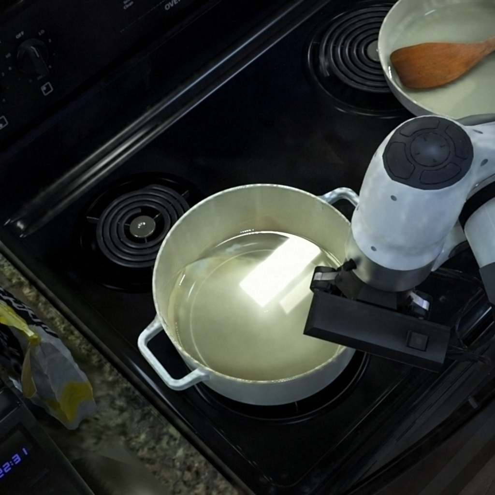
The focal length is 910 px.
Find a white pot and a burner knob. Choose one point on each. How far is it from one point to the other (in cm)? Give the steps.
White pot: pixel (215, 298), depth ≈ 109.0 cm
Burner knob: pixel (31, 48), depth ≈ 109.2 cm
Offset across the image ≈ 37.3 cm
Depth offset = 109.2 − 109.0 = 0.2 cm
Distance = √(offset across the image² + depth offset²) = √(37.3² + 0.2²) = 37.3 cm
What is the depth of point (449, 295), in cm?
113.6
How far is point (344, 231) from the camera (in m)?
1.047
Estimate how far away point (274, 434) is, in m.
1.060
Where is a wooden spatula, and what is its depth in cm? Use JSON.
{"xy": [464, 54], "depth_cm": 130.6}
